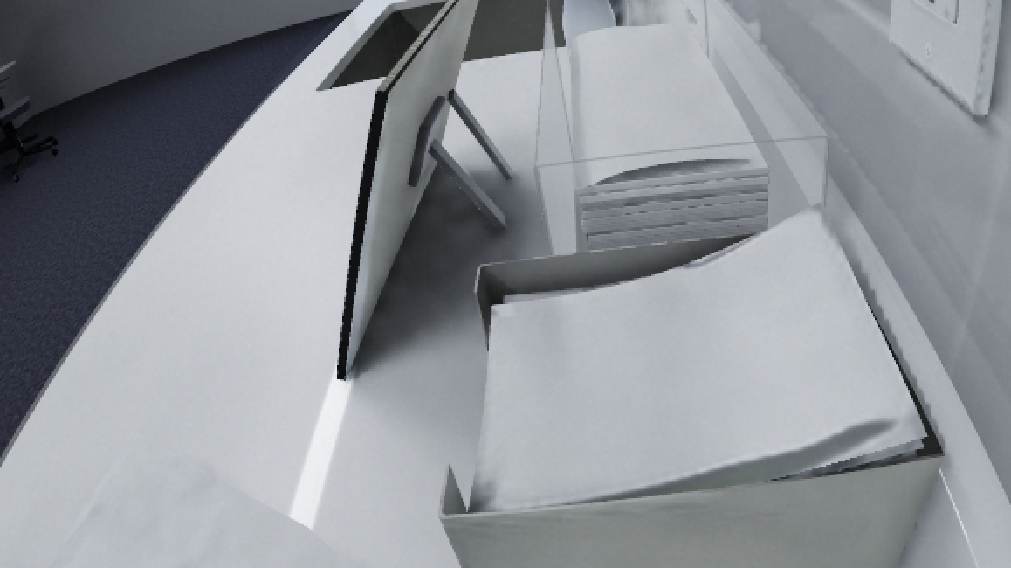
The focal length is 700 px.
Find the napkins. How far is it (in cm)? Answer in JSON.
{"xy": [634, 395], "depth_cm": 26.5}
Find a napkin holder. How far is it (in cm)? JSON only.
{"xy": [742, 546], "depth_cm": 22.9}
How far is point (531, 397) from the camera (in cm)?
27.6
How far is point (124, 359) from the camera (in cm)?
50.3
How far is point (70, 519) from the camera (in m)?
0.377
